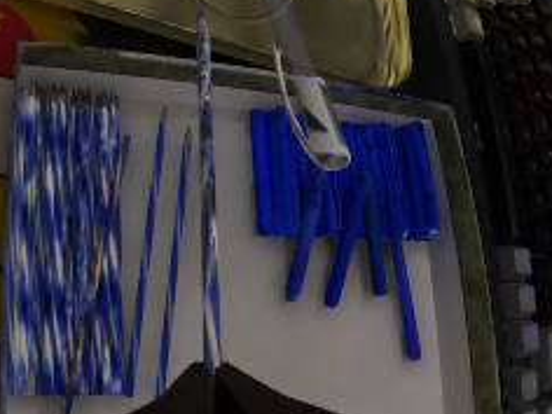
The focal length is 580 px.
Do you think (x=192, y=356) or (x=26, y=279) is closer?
(x=26, y=279)

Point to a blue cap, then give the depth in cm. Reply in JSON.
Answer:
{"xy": [281, 228], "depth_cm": 23.8}

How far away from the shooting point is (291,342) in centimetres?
23.4

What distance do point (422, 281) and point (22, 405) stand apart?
0.188 metres

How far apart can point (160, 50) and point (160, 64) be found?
4.1cm

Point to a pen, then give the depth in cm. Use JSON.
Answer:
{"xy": [314, 92], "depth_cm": 17.2}

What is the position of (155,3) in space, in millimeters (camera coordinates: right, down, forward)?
(-53, -92, 248)

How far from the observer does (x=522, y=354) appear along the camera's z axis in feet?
0.883

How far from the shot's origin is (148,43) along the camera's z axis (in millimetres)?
244

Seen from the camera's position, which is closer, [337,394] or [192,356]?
[192,356]

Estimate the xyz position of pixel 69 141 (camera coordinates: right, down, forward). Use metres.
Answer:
(-0.078, -0.025, 0.209)

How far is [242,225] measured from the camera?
0.781 feet

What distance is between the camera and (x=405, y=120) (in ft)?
0.931

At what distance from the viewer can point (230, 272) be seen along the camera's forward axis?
0.754 feet

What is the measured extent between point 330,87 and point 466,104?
0.343 ft

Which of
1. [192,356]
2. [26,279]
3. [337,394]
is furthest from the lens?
[337,394]

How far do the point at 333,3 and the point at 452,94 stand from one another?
8.2cm

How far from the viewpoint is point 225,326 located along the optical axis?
22.2 cm

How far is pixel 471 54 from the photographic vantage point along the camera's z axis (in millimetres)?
311
